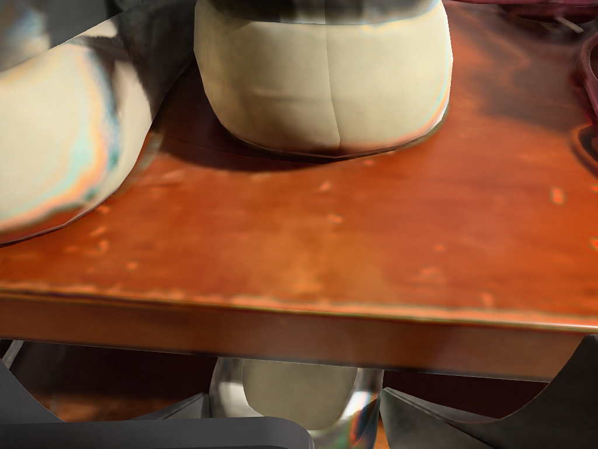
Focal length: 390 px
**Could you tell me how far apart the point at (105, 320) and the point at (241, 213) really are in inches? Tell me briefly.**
Roughly 1.8in.

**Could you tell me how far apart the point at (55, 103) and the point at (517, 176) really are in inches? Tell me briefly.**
Roughly 5.3in.

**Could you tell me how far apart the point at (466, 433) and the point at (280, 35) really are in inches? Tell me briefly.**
Roughly 4.1in.

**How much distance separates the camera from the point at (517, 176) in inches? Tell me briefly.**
The camera is 4.9in from the point at (517, 176).

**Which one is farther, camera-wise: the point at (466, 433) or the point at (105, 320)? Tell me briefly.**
The point at (105, 320) lies farther out.

